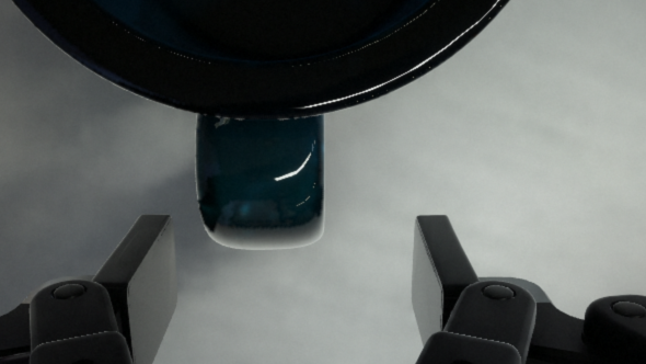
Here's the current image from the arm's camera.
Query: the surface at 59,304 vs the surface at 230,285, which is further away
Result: the surface at 230,285
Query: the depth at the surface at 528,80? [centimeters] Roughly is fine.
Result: about 21 cm
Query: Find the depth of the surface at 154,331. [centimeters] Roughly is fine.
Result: about 14 cm
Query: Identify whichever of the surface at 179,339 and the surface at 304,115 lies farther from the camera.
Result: the surface at 179,339
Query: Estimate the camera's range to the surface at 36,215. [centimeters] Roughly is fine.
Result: about 22 cm
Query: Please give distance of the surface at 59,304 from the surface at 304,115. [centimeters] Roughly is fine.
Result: about 5 cm
